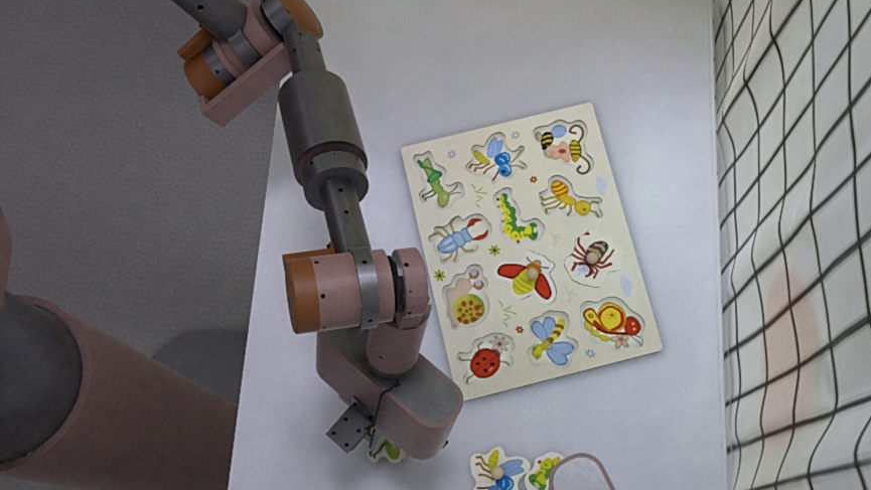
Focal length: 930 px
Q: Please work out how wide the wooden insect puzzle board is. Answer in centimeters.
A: about 22.3 cm
